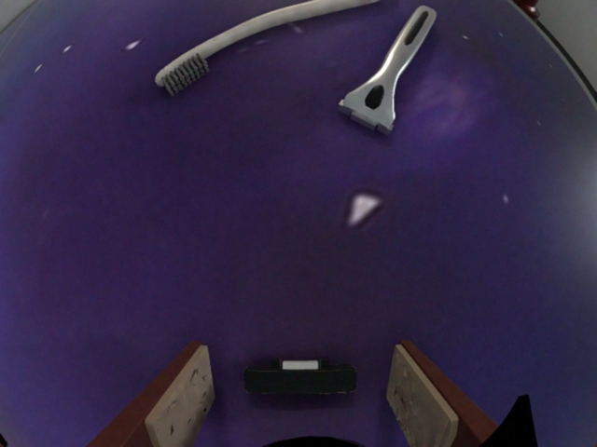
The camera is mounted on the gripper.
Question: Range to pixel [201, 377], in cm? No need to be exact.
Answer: Approx. 7 cm

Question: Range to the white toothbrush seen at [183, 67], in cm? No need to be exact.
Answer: Approx. 11 cm

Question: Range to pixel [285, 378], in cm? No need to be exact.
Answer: Approx. 8 cm

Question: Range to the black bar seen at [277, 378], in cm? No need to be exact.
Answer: Approx. 8 cm

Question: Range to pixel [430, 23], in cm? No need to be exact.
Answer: Approx. 12 cm

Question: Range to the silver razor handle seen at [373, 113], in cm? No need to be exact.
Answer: Approx. 11 cm

